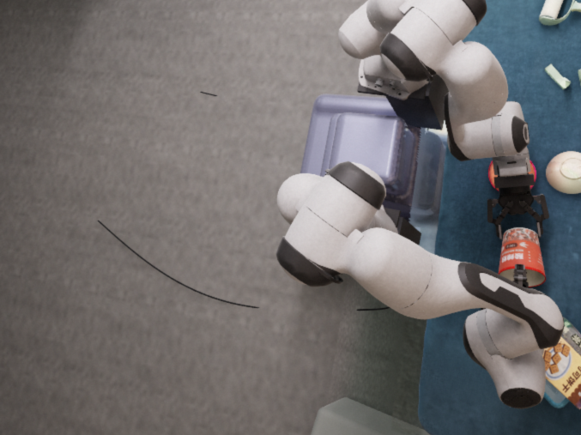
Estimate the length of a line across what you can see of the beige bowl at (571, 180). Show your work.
Physical span ≈ 10.8 cm
Edge pixels: (571, 151), (571, 193)
Span in pixels = 193 - 151 = 42 px
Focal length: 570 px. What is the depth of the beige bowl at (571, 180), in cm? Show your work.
Depth = focal length * physical span / span in pixels = 570 * 10.8 / 42 = 146.6 cm
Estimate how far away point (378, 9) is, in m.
1.113
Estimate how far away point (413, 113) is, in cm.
184.8
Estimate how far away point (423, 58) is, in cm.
103.4
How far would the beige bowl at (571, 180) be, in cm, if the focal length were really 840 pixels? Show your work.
Depth = focal length * physical span / span in pixels = 840 * 10.8 / 42 = 216.0 cm
